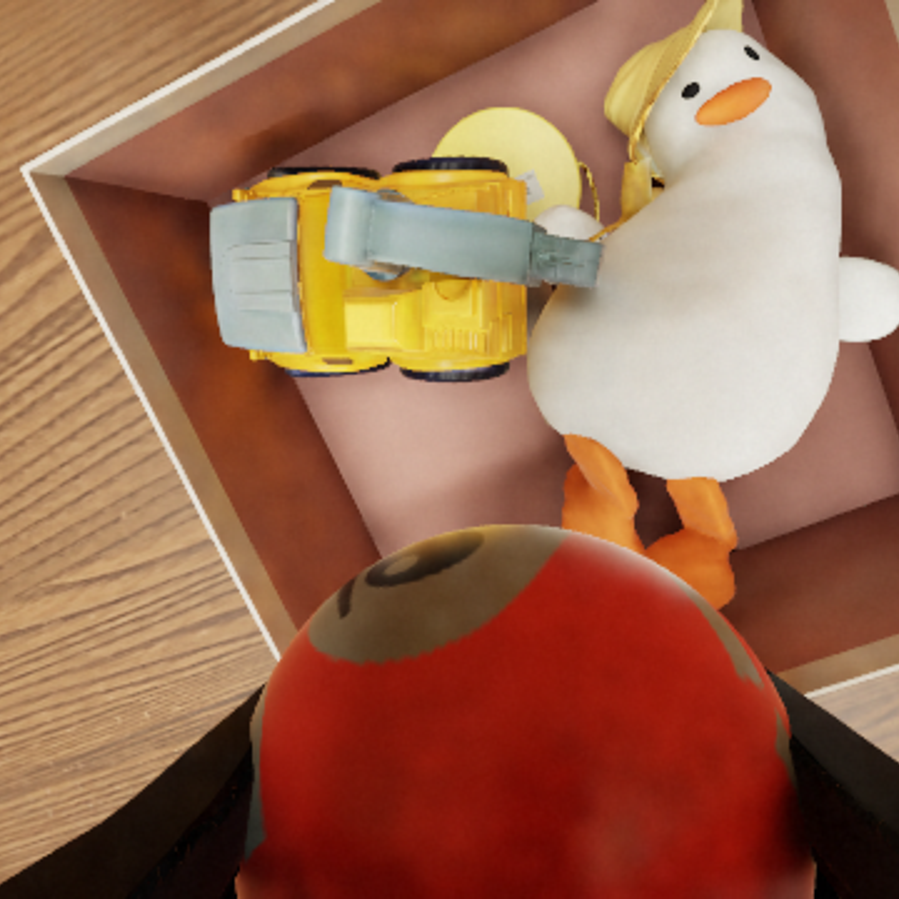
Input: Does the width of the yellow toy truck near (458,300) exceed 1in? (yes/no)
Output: yes
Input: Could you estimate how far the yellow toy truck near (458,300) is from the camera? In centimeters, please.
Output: about 18.8cm
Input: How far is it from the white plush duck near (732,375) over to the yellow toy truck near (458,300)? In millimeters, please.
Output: about 68mm
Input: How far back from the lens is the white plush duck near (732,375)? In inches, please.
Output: about 6.9in
